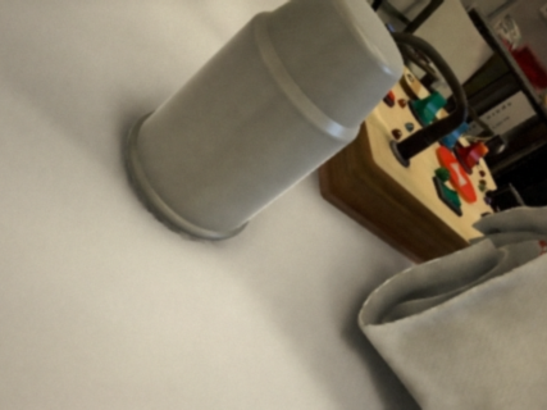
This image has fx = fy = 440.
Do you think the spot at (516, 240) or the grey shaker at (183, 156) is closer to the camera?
grey shaker at (183, 156)
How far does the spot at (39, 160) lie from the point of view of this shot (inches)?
4.2
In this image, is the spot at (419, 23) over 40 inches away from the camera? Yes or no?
Yes
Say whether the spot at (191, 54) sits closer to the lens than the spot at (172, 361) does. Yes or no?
No
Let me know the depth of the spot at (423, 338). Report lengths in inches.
5.7
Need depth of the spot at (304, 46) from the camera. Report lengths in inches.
3.8
